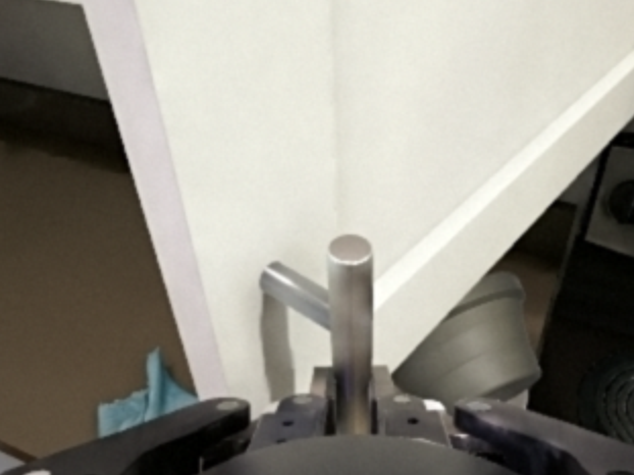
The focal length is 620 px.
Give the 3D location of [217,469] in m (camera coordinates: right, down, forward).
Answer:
(-0.010, 0.025, 0.065)

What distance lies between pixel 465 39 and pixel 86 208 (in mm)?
1072

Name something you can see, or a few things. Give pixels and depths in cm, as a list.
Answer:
- stove knob (622, 206): 79.5 cm

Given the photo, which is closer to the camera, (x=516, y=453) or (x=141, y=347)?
(x=516, y=453)

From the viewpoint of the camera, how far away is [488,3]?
0.778 ft

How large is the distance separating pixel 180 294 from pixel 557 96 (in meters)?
0.256

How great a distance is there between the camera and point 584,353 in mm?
858

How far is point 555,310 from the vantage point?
3.018ft

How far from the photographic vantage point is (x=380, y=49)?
0.641 ft

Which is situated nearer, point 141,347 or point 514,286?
point 514,286

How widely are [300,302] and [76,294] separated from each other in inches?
36.14

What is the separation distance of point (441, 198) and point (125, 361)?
2.377ft

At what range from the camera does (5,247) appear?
43.71 inches

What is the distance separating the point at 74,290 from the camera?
3.328 ft

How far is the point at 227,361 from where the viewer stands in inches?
7.31

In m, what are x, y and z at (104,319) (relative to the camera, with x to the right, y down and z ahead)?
(-0.322, 0.127, 0.960)

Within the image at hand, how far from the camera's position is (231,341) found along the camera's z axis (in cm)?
18.3
